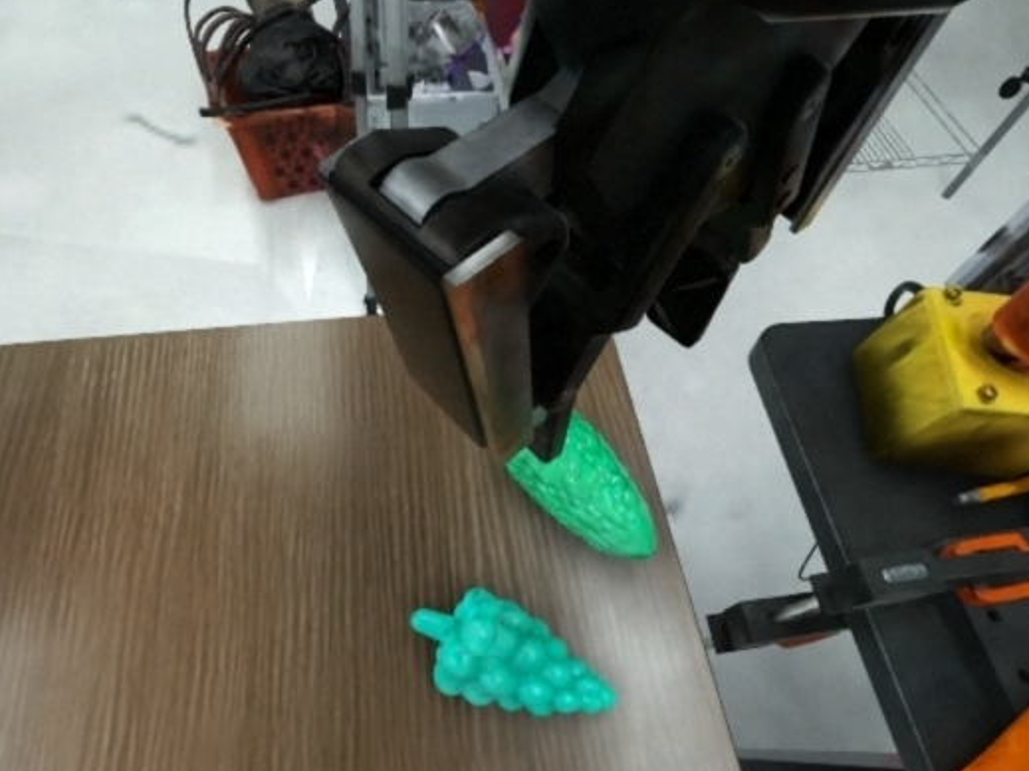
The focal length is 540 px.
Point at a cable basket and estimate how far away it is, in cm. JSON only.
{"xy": [298, 84], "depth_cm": 109.5}
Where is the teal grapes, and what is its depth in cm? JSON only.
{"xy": [520, 649], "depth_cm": 20.3}
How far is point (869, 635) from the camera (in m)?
0.25
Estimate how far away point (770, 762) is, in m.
0.50
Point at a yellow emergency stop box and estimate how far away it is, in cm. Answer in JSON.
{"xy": [964, 373], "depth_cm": 24.5}
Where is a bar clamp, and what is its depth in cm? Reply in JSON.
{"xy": [998, 561], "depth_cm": 22.4}
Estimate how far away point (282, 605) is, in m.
0.23
